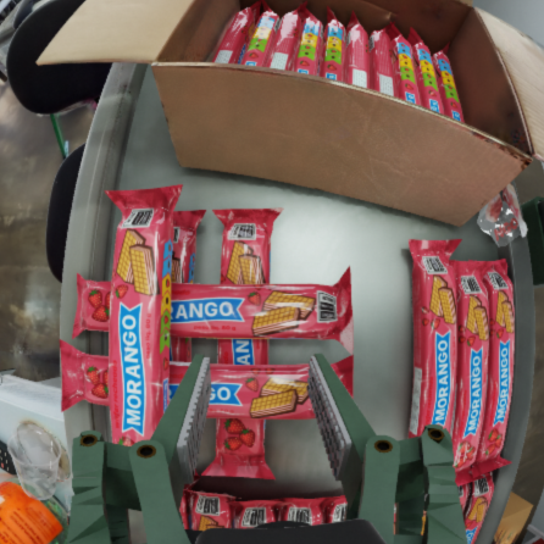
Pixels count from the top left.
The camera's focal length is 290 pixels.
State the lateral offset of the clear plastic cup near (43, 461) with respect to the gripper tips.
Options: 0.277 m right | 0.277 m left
0.277 m left
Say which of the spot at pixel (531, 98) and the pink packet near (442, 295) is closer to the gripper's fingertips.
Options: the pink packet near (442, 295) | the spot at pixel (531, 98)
the pink packet near (442, 295)
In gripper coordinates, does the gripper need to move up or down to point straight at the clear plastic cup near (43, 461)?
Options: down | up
down
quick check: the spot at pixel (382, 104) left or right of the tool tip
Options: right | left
right
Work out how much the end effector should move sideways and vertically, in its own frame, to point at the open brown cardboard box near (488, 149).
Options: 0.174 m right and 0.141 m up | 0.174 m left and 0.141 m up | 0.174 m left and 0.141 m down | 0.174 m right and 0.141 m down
0.174 m right and 0.141 m up
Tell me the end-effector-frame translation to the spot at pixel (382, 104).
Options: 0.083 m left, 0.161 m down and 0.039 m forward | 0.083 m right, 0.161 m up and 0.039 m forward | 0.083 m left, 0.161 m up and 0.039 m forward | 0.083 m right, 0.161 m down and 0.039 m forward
0.083 m right, 0.161 m up and 0.039 m forward
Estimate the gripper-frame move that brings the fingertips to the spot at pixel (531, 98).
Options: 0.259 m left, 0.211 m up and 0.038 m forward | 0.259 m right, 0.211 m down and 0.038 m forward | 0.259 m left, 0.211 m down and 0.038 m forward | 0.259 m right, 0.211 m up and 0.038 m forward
0.259 m right, 0.211 m up and 0.038 m forward
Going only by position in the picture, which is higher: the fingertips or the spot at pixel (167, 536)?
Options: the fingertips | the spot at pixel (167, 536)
the fingertips
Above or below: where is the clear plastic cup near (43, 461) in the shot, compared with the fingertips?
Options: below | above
below
